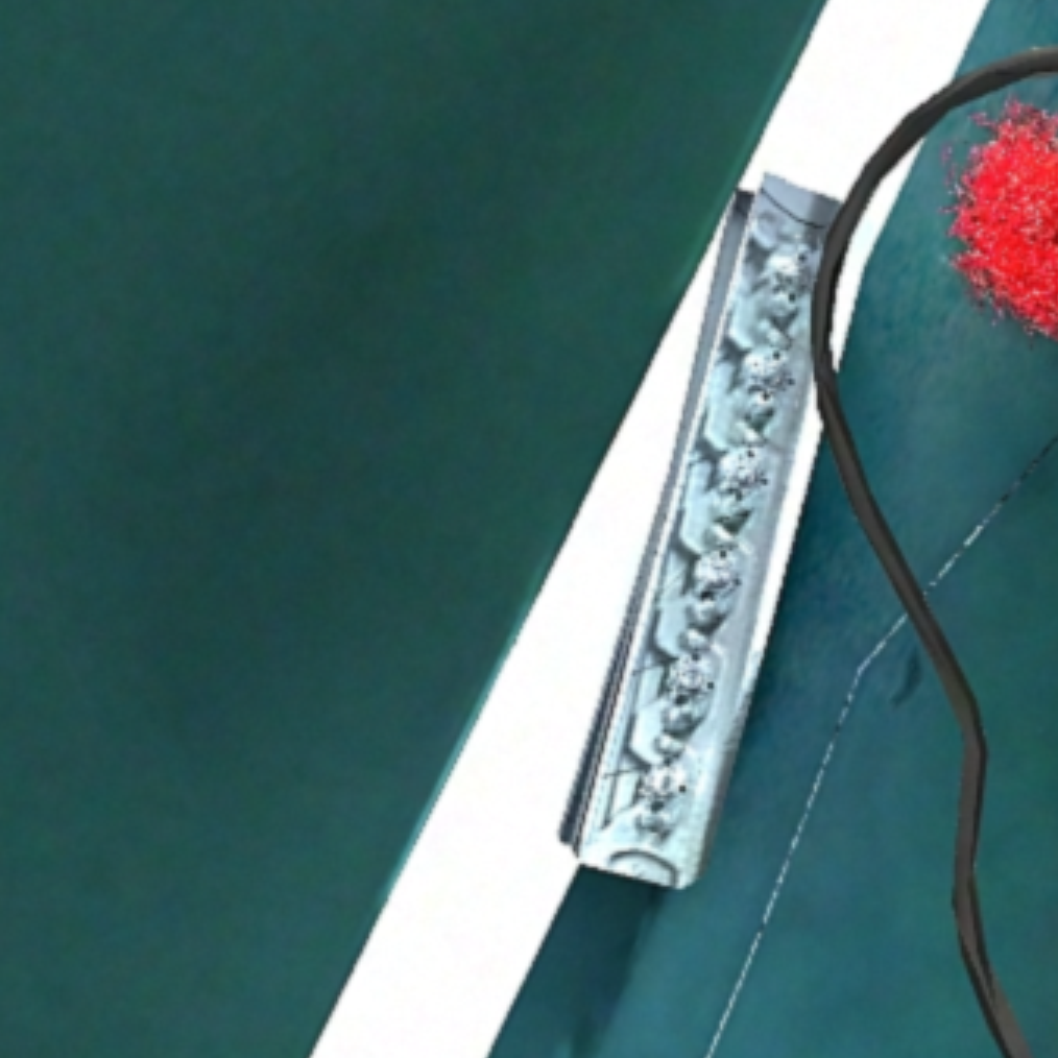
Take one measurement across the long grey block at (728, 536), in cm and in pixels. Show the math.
True size ≈ 20.2 cm
Endpoints: (636, 875), (822, 194)
Size in pixels = √((822 − 636)² + (875 − 194)²) = 706 px
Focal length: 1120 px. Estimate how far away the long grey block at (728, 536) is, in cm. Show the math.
Depth = focal length × true size / size in pixels = 1120 × 20.2 / 706 = 32.0 cm
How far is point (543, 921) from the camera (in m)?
0.354
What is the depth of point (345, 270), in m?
0.356
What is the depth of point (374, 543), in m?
0.353
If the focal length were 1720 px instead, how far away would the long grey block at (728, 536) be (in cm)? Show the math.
Depth = focal length × true size / size in pixels = 1720 × 20.2 / 706 = 49.2 cm
